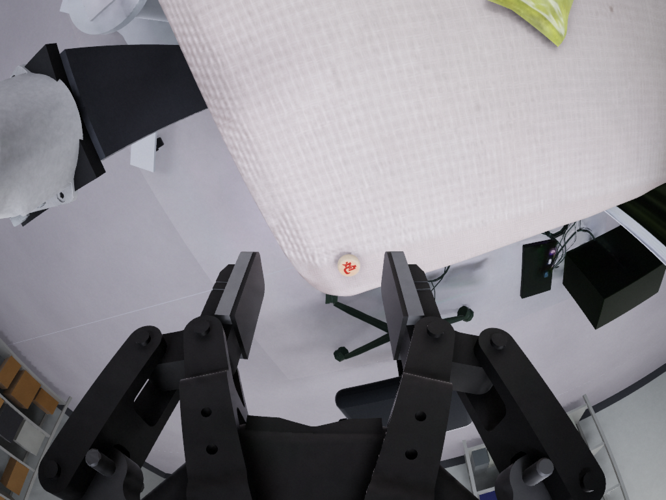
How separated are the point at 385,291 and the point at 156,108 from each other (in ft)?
1.439

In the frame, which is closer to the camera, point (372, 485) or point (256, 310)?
point (372, 485)

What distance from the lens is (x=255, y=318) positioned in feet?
0.382

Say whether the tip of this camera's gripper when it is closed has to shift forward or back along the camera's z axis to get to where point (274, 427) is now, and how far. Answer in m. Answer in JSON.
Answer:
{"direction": "back", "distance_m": 0.062}

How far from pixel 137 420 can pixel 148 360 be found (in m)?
0.018

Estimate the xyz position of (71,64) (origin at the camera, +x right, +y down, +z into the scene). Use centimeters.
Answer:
(-28.2, -20.0, 21.8)

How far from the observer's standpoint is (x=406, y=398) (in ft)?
0.204

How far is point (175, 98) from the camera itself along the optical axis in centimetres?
43.5

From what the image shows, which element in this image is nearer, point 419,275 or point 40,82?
point 419,275

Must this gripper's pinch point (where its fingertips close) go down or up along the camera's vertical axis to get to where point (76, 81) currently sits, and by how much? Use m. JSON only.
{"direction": "up", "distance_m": 0.192}

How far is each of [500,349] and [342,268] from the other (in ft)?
0.860

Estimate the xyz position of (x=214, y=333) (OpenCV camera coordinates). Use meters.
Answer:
(-0.033, 0.024, 0.083)

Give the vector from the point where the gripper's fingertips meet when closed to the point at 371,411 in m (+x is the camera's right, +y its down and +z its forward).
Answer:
(0.128, 0.512, 0.811)

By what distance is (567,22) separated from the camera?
7.17 inches

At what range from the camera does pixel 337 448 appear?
5.8 centimetres

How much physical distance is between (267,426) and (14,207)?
13.00 inches

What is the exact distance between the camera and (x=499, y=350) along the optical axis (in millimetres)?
77

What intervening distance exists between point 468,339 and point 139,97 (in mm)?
460

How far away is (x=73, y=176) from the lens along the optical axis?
26.8 centimetres

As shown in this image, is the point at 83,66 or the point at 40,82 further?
the point at 83,66

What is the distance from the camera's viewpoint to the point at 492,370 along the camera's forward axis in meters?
0.073

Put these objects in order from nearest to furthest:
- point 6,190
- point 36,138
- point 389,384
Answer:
point 6,190 < point 36,138 < point 389,384

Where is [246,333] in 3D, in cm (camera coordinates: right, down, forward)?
(-2.9, 2.9, 10.3)

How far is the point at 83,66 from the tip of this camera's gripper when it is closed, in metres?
0.368

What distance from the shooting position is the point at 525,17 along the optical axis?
0.189 metres

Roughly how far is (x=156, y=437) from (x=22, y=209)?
0.299 meters

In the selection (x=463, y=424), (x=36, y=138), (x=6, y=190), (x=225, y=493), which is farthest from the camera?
(x=463, y=424)
